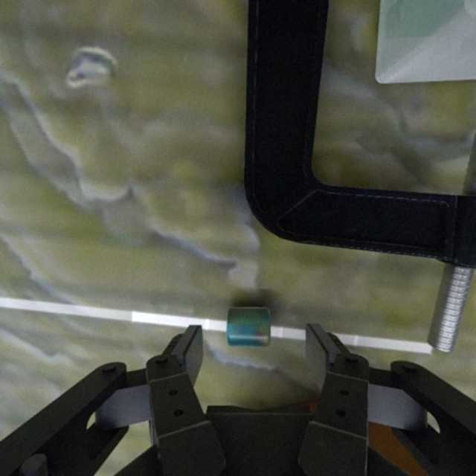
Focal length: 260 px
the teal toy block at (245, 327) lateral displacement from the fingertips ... 0.005 m to the left
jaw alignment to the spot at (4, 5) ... 0.146 m to the left and 0.193 m up
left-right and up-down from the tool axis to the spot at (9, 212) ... 0.165 m to the left and 0.074 m up
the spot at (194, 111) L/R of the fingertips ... left
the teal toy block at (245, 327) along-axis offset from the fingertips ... 0.018 m
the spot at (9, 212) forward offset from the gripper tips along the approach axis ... 0.029 m
